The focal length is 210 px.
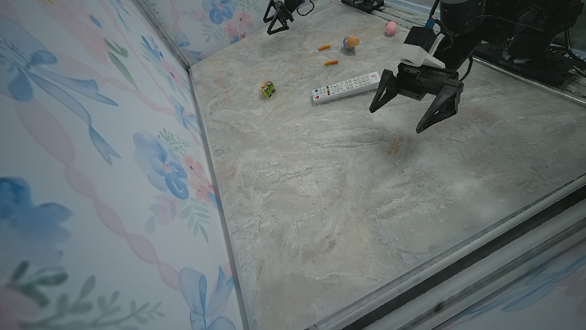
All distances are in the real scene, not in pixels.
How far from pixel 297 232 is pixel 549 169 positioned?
43.8 cm

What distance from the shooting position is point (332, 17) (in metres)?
0.877

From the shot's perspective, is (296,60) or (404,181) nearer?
(404,181)

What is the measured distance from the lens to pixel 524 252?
33.7cm

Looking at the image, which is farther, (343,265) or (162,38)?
(162,38)

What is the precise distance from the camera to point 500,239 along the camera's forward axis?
40.3 cm

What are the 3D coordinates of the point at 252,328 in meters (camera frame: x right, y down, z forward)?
(-0.066, 0.265, 0.347)

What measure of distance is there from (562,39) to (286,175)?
2.314 feet

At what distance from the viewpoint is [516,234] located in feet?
1.315

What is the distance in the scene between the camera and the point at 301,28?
2.950ft

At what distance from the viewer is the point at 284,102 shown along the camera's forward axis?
0.651 metres

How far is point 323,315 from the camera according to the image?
329 mm

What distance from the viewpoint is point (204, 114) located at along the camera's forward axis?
29.10 inches

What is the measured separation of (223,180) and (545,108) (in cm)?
69.5

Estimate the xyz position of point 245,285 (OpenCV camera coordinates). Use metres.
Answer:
(-0.086, 0.217, 0.387)

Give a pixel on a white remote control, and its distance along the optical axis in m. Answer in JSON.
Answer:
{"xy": [361, 82], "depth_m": 0.570}

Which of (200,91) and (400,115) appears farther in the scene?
(200,91)

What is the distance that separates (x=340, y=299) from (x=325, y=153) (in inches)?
11.43
